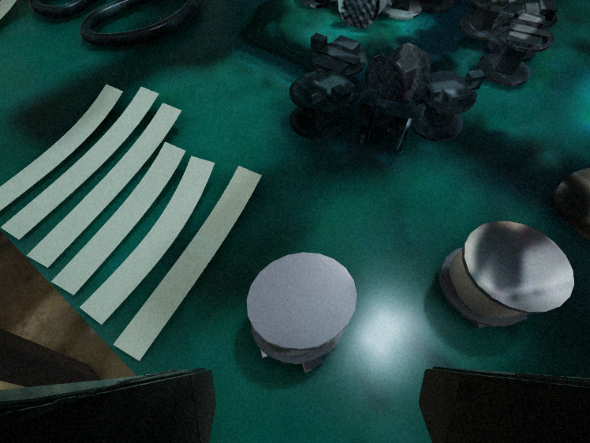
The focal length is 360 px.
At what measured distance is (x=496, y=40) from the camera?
0.233m

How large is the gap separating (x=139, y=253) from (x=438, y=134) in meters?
0.156

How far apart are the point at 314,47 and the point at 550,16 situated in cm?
13.8

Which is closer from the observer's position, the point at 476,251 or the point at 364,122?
the point at 476,251

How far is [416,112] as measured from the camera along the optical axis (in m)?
0.197

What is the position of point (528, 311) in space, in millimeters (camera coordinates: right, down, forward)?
(72, 28, 112)

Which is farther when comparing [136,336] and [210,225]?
[210,225]

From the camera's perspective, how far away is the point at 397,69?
0.176 m

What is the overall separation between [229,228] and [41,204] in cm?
8.8

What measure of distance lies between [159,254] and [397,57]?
0.158 meters

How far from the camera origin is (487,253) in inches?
4.78

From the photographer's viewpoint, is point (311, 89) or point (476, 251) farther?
point (311, 89)

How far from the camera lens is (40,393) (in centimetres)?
3.3

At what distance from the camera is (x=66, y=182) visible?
17.0 cm

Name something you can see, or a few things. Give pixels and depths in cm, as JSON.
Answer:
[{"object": "empty black bobbin", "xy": [374, 112], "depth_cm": 16.4}, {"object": "white tape strip", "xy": [156, 246], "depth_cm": 15.1}, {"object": "grey spool", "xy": [310, 303], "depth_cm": 11.4}]

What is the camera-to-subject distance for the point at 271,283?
117mm

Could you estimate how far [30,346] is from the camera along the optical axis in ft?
2.046

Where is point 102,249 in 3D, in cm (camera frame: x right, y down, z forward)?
(-8.0, 1.2, 15.1)
